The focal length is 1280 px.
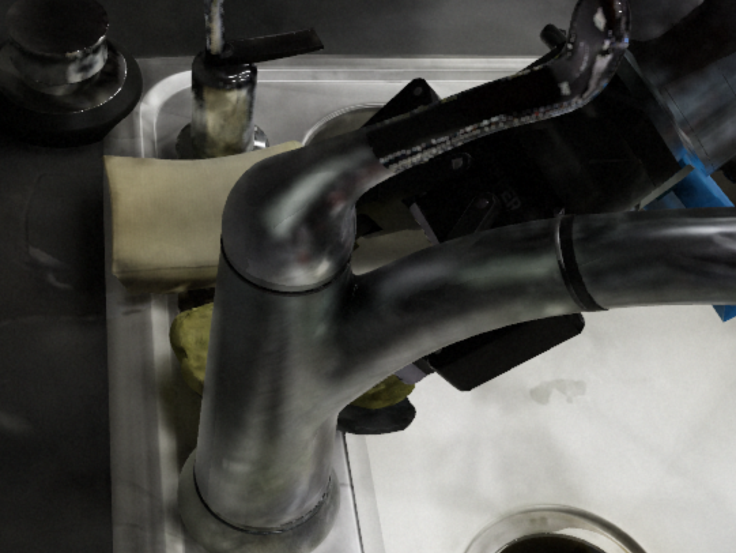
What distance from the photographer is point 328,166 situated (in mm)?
378

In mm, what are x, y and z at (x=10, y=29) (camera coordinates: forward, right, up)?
(629, -175, 121)

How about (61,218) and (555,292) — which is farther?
(61,218)

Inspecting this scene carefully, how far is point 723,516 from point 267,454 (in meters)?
0.349

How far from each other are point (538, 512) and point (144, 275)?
0.869ft

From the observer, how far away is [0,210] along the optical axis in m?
0.614

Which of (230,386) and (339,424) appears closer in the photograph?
(230,386)

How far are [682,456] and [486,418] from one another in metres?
0.115

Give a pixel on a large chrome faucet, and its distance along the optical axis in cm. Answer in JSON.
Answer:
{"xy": [252, 469], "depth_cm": 46.7}

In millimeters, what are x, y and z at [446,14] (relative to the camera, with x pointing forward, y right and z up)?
(759, 47, 155)

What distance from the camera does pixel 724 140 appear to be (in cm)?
48.9

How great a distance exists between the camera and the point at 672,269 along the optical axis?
0.379 meters

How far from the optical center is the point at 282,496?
0.482 m

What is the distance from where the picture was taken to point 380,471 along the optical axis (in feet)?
2.275

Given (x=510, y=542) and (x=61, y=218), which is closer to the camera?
(x=61, y=218)

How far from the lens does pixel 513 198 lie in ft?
1.687

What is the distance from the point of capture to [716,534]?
27.62 inches
